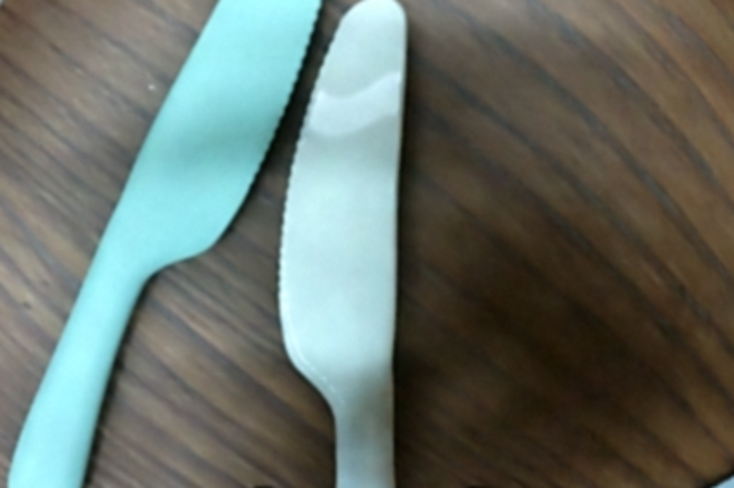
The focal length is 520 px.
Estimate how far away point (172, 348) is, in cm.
10.7
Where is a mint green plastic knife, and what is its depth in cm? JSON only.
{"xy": [263, 53], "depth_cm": 8.1}
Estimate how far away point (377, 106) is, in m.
0.09
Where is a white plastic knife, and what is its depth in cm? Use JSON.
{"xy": [348, 150], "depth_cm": 8.8}
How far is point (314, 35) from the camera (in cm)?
8.5
